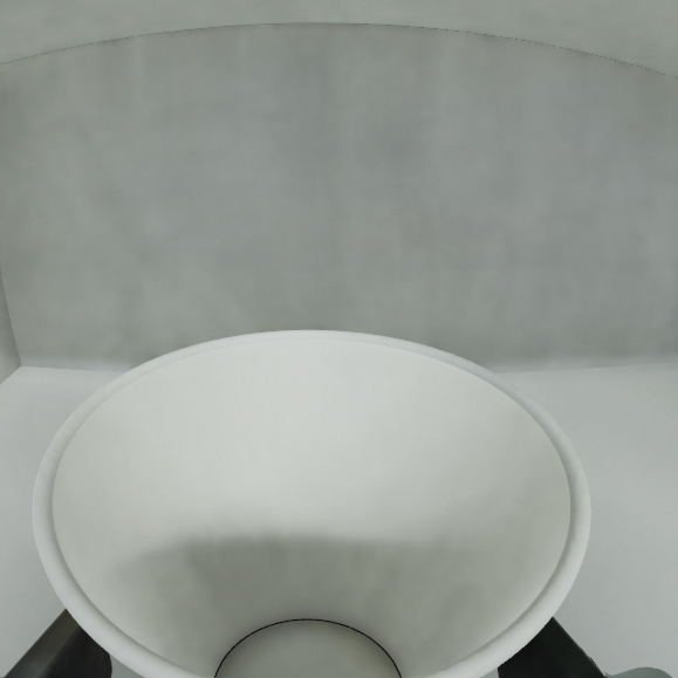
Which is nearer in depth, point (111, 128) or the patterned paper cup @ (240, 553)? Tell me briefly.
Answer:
The patterned paper cup @ (240, 553) is nearer.
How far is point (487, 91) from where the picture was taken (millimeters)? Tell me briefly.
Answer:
Somewhere near 250 mm.
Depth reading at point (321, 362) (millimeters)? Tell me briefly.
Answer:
Point (321, 362) sits about 112 mm away.
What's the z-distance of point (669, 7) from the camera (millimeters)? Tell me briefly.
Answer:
Depth: 125 mm.
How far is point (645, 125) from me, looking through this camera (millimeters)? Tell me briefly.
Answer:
Roughly 259 mm.
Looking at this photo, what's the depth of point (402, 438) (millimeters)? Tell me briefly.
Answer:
Its depth is about 112 mm.
